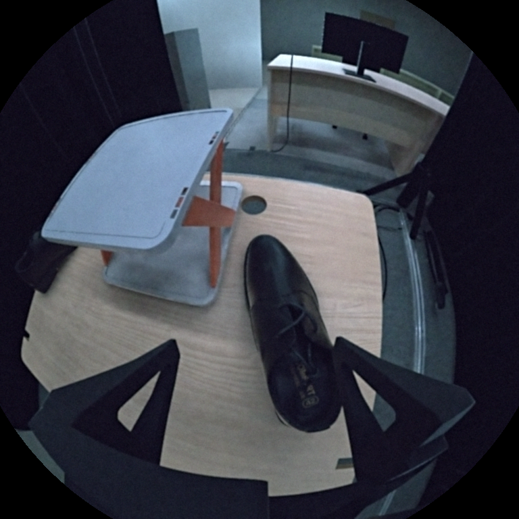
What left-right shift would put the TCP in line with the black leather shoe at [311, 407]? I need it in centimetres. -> 6.6 cm to the right.
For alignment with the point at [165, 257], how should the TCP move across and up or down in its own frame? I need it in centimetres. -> 15.8 cm to the left and 2.8 cm down.
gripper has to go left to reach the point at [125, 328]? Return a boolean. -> True
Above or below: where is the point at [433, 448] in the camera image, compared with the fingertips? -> Below.
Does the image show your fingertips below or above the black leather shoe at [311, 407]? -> Above.
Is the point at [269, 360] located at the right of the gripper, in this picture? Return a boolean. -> True
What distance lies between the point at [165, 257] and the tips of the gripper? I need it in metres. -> 0.281 m.
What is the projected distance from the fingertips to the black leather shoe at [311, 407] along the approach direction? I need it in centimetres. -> 4.5 cm.
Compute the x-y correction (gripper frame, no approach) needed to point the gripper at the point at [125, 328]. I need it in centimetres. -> 22.6 cm to the left and 12.6 cm down.
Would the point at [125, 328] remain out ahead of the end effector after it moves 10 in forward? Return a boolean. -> False
